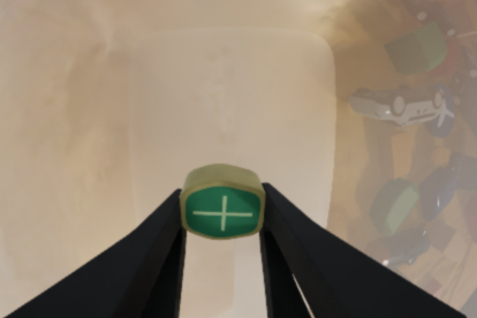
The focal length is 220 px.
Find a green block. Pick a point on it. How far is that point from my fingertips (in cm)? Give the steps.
Where the fingertips would meet: at (222, 197), depth ≈ 8.6 cm
Green block: at (227, 187), depth ≈ 7.1 cm
Forward = object depth − fingertip depth = 7.1 − 8.6 = -1.5 cm
Right of the fingertips ≈ 0.2 cm
Down from the fingertips ≈ -0.6 cm
Total distance = √(forward² + right² + down²) = √((-1.5)² + 0.2² + (-0.6)²) = 1.6 cm
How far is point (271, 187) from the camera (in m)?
0.075
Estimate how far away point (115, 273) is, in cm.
3.4
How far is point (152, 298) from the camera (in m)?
0.061
